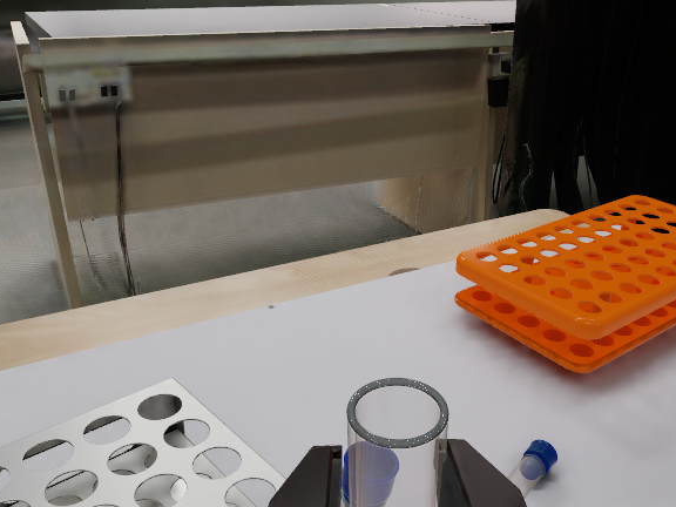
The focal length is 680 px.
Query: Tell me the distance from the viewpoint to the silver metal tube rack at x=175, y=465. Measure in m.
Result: 0.27m
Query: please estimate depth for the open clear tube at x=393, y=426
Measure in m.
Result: 0.11m
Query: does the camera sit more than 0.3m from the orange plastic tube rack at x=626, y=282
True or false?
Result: true
